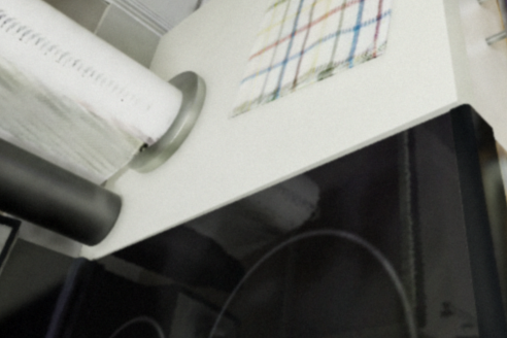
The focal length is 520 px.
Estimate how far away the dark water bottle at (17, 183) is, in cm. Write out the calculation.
Physical size ~ 8.1 cm
Edges: (6, 213), (30, 152)
Size in pixels = sqrt((30 - 6)**2 + (213 - 152)**2) = 66 px
Depth = focal length * physical size / size in pixels = 520 * 8.1 / 66 = 63.8 cm
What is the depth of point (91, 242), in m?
0.72
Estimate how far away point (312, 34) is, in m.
0.64
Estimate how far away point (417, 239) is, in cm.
38.3
